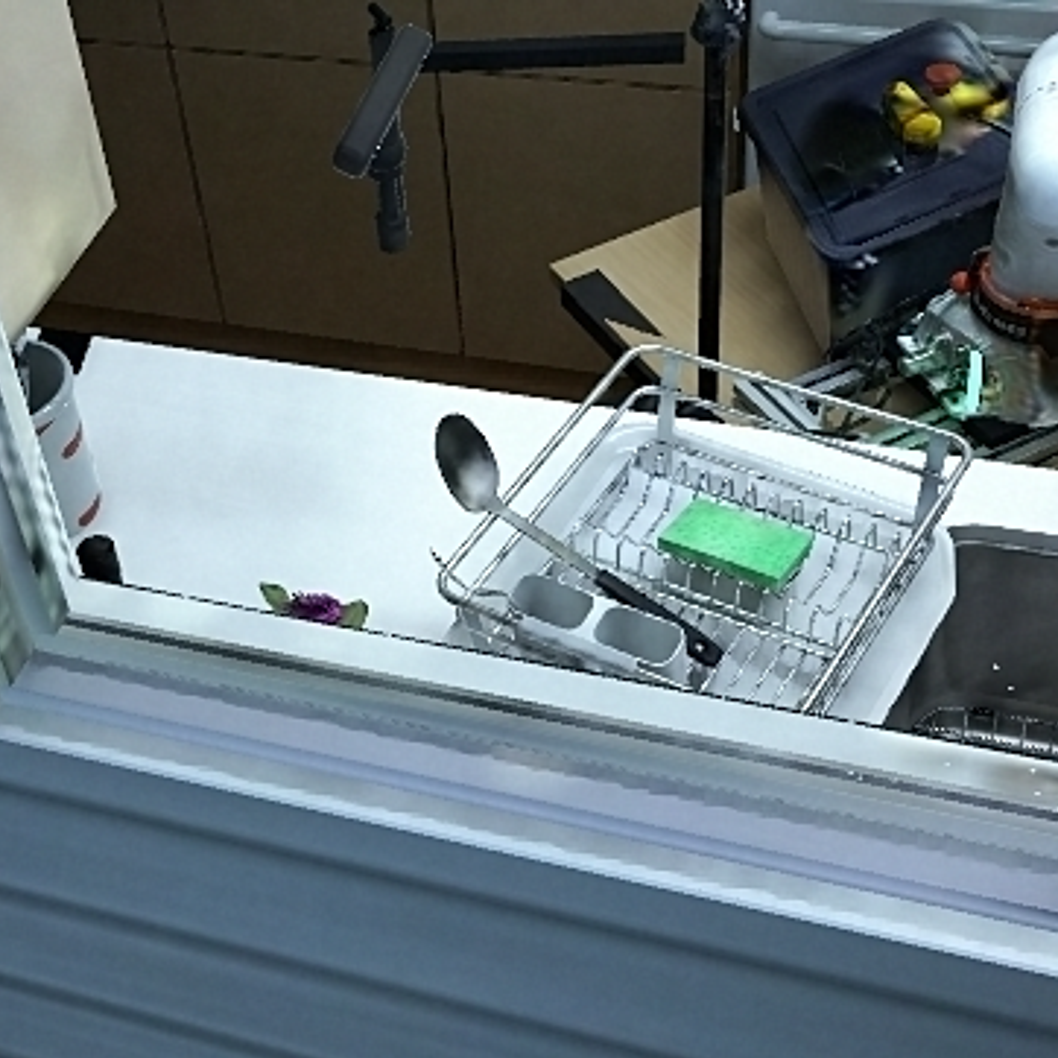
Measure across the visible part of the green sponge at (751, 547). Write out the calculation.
True size ≈ 12.1 cm
Edge pixels: (672, 521), (799, 564)
Size in the image = √((799 - 672)² + (564 - 521)²) = 134 px
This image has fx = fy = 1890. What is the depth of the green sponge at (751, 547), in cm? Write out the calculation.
Distance = focal length × true size / size in the image = 1890 × 12.1 / 134 = 170.7 cm
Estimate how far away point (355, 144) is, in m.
1.57
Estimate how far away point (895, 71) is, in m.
2.30
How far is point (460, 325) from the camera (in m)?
3.27
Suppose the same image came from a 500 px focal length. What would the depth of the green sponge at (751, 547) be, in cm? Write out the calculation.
Distance = focal length × true size / size in the image = 500 × 12.1 / 134 = 45.1 cm
